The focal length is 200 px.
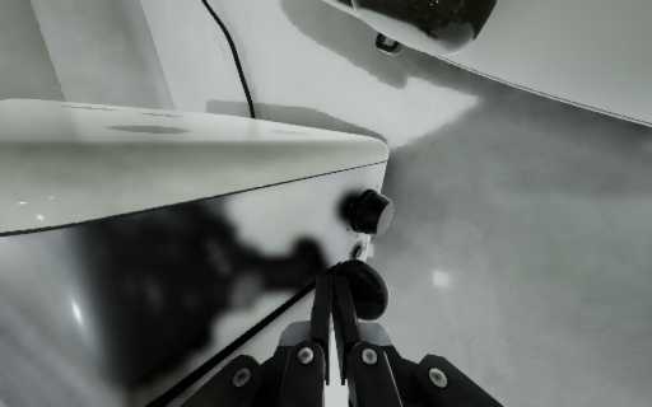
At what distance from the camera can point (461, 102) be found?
127 millimetres

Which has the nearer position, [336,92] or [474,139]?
[474,139]

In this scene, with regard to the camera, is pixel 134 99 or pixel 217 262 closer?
pixel 217 262

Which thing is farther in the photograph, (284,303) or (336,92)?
(336,92)

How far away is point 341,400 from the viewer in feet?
0.961

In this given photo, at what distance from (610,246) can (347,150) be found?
14.2cm

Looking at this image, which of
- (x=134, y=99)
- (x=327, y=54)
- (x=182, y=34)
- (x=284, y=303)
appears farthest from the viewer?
(x=134, y=99)

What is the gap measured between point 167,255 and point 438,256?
169mm

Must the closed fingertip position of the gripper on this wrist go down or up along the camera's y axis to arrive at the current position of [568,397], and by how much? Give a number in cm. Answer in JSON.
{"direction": "down", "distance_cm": 7.5}

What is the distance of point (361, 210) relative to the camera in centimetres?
11.8

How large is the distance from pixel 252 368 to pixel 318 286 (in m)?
0.042

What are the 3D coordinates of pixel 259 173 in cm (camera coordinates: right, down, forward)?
(-2.1, -0.9, 6.3)

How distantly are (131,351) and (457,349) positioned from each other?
21.1 centimetres

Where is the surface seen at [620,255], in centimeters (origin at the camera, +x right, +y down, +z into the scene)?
(14.7, 2.6, 10.1)

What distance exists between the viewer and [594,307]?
4.38 inches

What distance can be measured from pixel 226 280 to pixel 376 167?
0.099 m

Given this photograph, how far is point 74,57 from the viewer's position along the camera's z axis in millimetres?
348

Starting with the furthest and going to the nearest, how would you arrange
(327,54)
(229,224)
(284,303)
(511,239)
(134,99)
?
(134,99)
(327,54)
(511,239)
(284,303)
(229,224)

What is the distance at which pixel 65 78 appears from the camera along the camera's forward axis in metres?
0.337

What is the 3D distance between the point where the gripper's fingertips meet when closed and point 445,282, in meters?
0.105

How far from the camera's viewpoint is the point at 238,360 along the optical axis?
0.206 feet

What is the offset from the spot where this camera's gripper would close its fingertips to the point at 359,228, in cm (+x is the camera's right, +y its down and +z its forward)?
(1.7, -3.2, 1.3)

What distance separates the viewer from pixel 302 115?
21.4 cm

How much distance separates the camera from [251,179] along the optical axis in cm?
6.2

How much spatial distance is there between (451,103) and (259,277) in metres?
0.151

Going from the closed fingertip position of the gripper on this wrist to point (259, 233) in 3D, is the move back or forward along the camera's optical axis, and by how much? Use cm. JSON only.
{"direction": "back", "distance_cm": 3.9}

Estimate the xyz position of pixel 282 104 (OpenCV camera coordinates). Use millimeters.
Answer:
(-50, -112, 230)
